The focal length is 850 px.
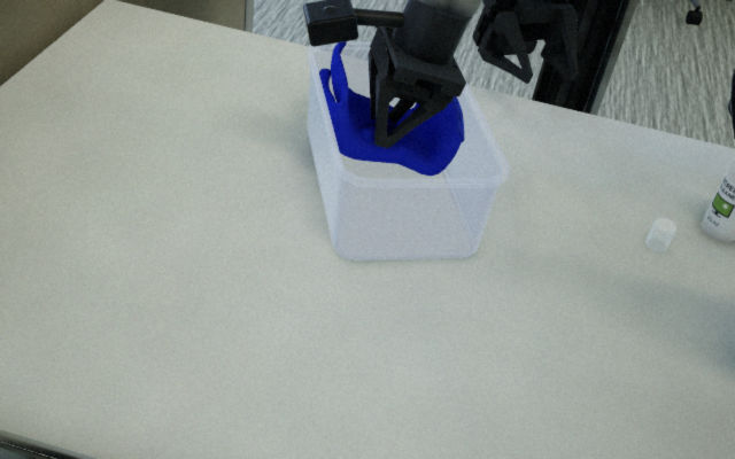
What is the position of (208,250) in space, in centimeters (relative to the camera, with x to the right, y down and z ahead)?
(-13.9, 1.9, 73.9)

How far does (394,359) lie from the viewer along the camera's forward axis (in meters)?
0.672

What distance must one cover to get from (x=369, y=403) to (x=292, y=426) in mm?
62

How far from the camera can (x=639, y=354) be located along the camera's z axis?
71.3 cm

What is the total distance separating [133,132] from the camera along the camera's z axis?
2.814 feet

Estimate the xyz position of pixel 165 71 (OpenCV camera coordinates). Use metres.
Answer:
(-0.227, -0.178, 0.954)

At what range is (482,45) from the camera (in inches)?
38.65

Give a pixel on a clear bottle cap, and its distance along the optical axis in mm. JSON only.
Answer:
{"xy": [659, 242], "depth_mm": 815}

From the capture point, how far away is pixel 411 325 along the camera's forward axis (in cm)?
70.3

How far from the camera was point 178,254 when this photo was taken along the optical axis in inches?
28.77

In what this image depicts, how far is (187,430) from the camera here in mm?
595

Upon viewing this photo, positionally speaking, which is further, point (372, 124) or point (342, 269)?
point (372, 124)

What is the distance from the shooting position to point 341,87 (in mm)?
769

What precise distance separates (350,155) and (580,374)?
0.291 metres

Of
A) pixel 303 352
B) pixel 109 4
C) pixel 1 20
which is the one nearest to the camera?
pixel 303 352

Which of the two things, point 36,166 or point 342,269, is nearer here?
point 342,269

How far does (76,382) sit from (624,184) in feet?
1.925

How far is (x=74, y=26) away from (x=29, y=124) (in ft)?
0.684
